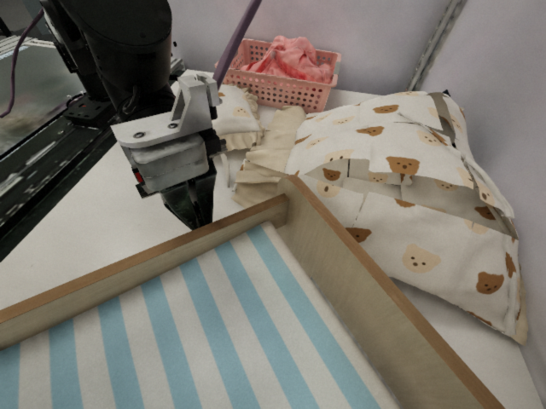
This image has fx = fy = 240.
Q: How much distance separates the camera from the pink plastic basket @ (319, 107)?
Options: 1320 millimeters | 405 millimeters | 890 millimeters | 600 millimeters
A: 600 millimeters
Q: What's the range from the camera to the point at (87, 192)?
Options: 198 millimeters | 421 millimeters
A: 421 millimeters
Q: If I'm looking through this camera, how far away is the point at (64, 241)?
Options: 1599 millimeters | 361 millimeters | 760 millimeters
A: 361 millimeters
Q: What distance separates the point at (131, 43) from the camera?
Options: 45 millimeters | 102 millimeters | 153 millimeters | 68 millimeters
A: 153 millimeters
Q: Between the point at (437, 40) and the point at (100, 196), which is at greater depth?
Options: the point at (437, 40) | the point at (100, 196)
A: the point at (437, 40)
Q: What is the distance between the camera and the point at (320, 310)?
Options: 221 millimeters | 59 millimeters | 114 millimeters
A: 221 millimeters
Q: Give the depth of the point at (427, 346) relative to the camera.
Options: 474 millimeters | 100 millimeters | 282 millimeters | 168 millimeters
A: 168 millimeters
